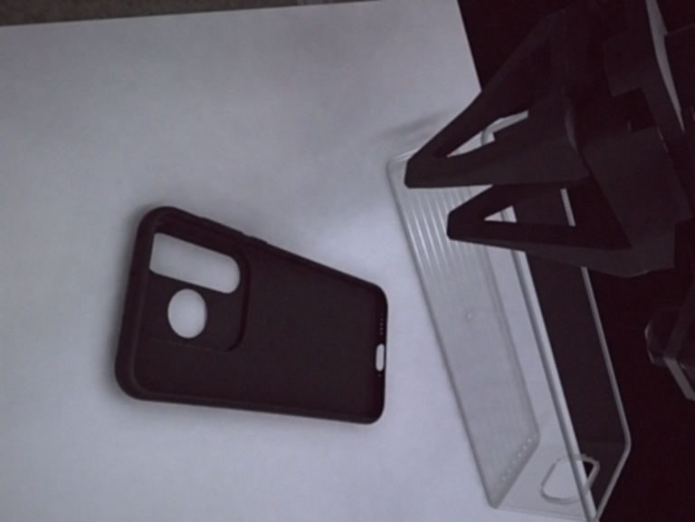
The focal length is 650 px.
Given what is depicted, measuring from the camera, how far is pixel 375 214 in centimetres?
39.4

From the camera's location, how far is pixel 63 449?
0.23 meters

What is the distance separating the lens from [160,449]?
0.863 feet

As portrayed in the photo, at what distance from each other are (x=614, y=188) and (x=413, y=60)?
0.888 ft

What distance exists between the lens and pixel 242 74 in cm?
32.5

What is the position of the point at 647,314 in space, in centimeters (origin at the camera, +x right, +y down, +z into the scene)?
(64.4, 11.4, 139.6)

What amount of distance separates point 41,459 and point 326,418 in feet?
0.45

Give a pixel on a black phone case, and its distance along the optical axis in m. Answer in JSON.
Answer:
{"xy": [292, 352], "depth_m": 0.320}

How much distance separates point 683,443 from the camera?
149.3 cm

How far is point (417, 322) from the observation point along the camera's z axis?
0.41m

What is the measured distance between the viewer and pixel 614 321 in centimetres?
146.3

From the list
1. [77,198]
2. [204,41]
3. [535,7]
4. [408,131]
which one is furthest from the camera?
[535,7]

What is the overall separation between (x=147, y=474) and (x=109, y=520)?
0.070ft

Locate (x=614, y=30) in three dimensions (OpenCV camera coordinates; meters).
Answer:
(0.094, -0.081, 0.230)

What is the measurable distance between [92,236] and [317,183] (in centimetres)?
13.7

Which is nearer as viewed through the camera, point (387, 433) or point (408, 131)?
point (387, 433)

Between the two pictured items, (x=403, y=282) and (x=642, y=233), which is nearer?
(x=642, y=233)

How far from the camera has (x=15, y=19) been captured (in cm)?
87.4
